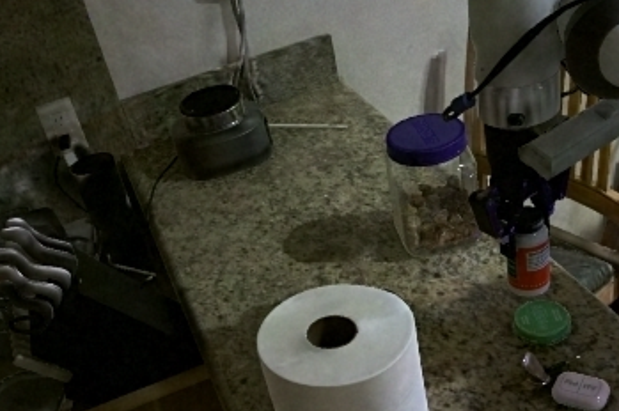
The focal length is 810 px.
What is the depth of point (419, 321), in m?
1.095
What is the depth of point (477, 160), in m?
1.875
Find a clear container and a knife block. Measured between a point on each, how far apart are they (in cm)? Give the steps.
Clear container: at (421, 225), depth ≈ 116.7 cm
Knife block: at (110, 310), depth ≈ 115.3 cm
Difference in the image plane ≈ 45.9 cm
Depth difference = 116.7 - 115.3 = 1.4 cm
Distance = sqrt(difference in the image plane^2 + depth difference^2) = sqrt(45.9^2 + 1.4^2) = 45.9 cm
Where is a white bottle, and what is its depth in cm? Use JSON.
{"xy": [534, 268], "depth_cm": 96.7}
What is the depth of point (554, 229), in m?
1.801
